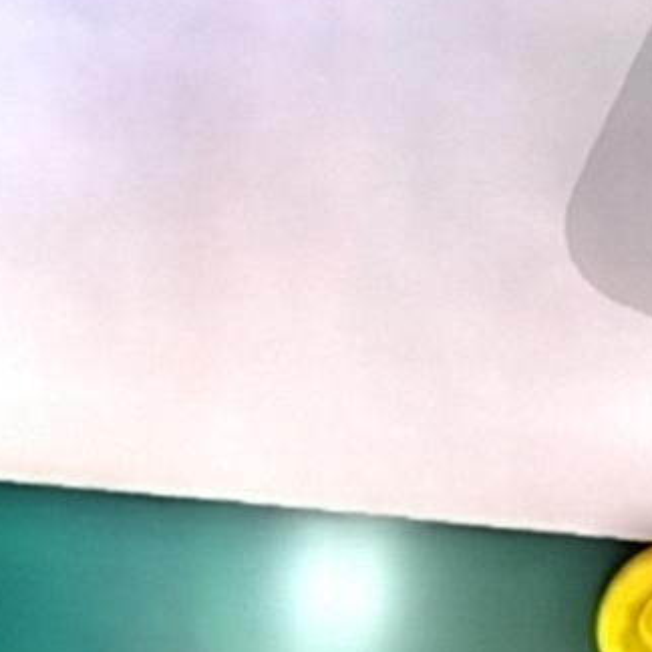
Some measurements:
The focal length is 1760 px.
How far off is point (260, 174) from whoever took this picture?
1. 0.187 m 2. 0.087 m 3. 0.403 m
1. 0.187 m

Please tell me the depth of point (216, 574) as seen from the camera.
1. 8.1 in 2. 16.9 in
1. 8.1 in

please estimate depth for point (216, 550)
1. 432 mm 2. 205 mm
2. 205 mm

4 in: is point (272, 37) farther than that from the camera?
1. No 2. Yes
2. Yes

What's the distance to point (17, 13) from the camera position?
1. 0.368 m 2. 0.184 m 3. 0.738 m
2. 0.184 m

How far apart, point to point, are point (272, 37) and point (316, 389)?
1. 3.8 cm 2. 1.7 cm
1. 3.8 cm

